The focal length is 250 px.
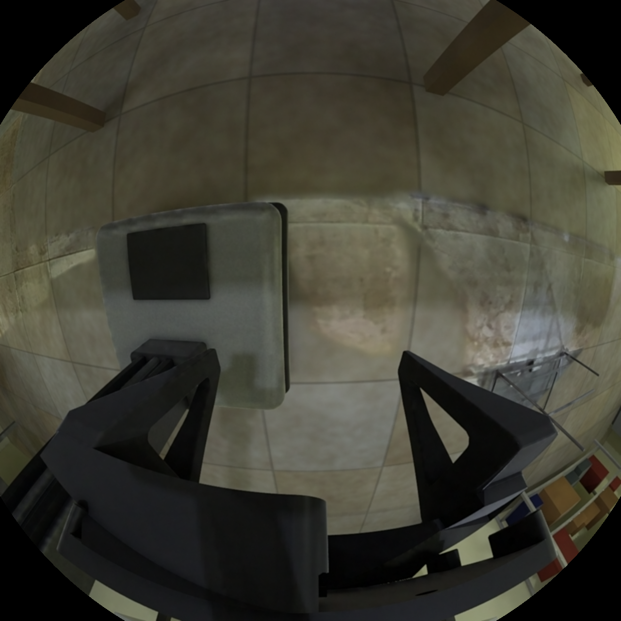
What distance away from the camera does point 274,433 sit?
806 millimetres

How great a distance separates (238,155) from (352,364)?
66.7 cm

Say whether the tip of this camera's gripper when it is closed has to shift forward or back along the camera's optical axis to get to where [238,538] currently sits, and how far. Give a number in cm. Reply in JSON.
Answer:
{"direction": "back", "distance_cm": 8.9}

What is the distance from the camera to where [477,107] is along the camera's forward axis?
470 millimetres

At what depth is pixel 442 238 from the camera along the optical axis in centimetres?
60.7

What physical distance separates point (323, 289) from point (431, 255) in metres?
0.314

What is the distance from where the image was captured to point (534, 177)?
0.525 meters

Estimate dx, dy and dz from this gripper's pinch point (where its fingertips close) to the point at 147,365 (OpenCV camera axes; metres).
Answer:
(-0.295, 0.076, 0.261)

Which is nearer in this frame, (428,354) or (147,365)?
(147,365)

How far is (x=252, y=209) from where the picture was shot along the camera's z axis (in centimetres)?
42.1

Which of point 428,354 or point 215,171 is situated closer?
point 215,171

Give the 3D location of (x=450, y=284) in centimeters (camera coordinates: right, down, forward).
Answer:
(40.9, -7.7, 64.6)

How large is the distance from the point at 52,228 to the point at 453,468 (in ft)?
4.061

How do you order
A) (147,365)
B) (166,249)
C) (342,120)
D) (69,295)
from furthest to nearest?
1. (69,295)
2. (342,120)
3. (166,249)
4. (147,365)

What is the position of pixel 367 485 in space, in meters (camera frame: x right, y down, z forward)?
(0.261, 0.795, 0.920)

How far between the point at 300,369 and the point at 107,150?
96.9 centimetres

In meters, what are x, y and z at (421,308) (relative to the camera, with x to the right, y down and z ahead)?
(0.318, -0.006, 0.668)

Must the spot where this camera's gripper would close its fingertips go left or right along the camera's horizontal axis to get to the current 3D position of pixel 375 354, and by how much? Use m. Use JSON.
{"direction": "right", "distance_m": 0.193}

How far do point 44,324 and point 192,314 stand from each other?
3.375ft

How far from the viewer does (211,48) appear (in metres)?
0.414

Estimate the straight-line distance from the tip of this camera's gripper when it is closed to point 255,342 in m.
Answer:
0.395

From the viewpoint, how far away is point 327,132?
52.5 cm

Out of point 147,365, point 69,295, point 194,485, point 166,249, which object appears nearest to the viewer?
point 194,485

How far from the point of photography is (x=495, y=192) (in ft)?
1.825

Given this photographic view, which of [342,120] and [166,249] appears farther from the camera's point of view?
[342,120]

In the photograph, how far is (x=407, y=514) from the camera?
1.054 meters

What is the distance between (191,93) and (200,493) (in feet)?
2.815
